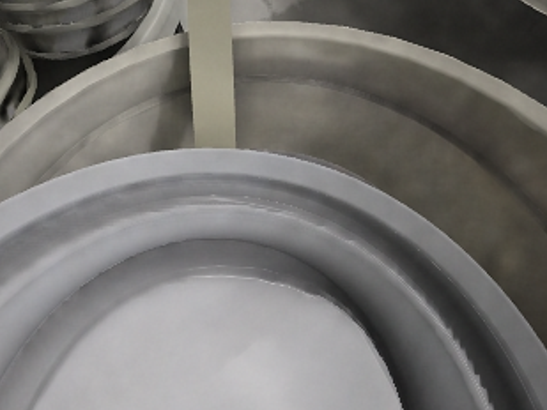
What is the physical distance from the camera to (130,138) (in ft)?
0.261

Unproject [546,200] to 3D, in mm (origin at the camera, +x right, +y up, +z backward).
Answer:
(59, 1, -73)

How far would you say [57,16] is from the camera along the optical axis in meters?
0.104

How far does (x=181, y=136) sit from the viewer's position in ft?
0.298

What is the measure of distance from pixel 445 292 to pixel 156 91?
0.085 metres

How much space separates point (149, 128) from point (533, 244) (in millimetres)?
106

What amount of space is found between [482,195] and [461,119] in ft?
0.067

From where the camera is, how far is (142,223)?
3.7 centimetres

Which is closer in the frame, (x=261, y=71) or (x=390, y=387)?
(x=390, y=387)

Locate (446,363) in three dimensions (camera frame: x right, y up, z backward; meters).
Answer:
(0.025, -0.025, -0.047)

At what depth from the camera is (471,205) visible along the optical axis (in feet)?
0.274

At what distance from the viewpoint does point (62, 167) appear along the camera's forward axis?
6.7 centimetres

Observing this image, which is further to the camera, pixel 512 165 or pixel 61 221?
pixel 512 165

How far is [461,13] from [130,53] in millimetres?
184

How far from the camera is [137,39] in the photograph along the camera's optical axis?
4.05 inches

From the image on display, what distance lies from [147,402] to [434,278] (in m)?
0.049

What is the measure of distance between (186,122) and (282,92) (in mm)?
33

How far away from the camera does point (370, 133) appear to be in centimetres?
9.2

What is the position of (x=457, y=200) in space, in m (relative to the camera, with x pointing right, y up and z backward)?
(0.049, 0.001, -0.086)

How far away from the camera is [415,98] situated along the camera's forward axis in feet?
0.268
